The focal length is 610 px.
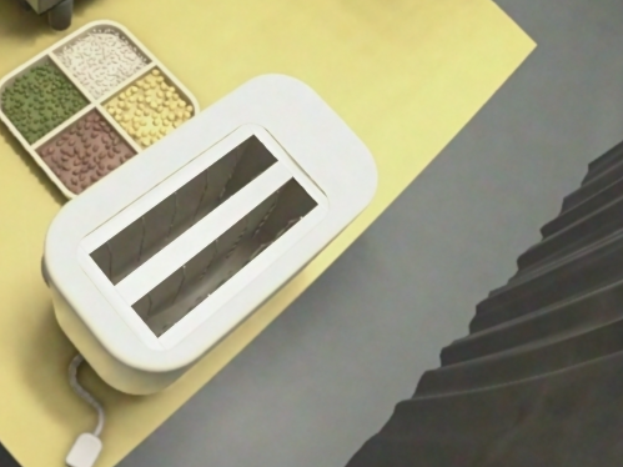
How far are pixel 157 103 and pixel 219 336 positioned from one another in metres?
0.287

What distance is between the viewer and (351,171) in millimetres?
422

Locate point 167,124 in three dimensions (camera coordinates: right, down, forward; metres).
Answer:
(-0.134, -0.102, 0.554)

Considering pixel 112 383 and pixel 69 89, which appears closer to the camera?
pixel 112 383

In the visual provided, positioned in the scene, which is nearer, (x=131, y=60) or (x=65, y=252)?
(x=65, y=252)

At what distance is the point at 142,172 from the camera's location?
37.2 centimetres

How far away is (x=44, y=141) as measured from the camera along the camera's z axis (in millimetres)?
502

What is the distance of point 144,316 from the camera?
43.6 cm

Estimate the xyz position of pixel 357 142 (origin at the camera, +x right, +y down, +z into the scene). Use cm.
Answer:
(3.3, -6.4, 43.2)

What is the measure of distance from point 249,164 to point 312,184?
59mm

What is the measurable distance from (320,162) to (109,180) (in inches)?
5.62

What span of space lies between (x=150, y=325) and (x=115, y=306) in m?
0.098

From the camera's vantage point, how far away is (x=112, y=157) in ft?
1.727

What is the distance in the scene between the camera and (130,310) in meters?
0.343

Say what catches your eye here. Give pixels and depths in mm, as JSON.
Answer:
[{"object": "white divided tray", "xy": [11, 76], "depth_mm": 511}]

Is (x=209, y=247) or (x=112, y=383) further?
(x=112, y=383)

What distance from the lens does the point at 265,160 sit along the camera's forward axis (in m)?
0.422

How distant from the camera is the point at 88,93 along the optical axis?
0.531 meters
